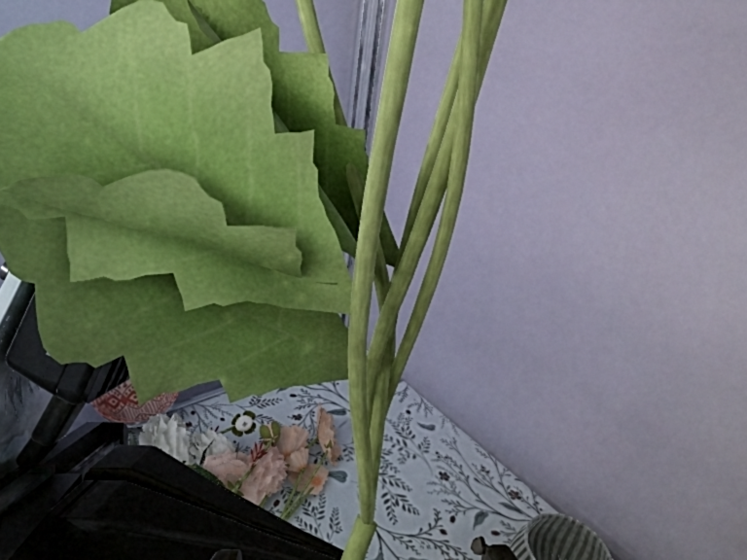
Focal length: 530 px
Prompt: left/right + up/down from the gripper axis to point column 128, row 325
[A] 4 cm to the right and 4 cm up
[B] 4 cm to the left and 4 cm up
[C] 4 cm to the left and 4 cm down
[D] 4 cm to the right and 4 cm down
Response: B

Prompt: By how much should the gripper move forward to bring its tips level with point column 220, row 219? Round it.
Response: 2 cm

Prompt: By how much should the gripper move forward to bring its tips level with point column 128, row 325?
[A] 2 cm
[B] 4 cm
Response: A

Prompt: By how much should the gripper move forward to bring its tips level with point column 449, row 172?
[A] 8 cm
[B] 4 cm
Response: B

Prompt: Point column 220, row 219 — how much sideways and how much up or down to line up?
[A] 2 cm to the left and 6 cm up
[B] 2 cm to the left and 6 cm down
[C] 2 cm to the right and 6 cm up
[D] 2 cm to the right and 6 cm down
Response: A

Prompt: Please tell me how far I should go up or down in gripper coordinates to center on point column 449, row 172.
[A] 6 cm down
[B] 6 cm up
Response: B

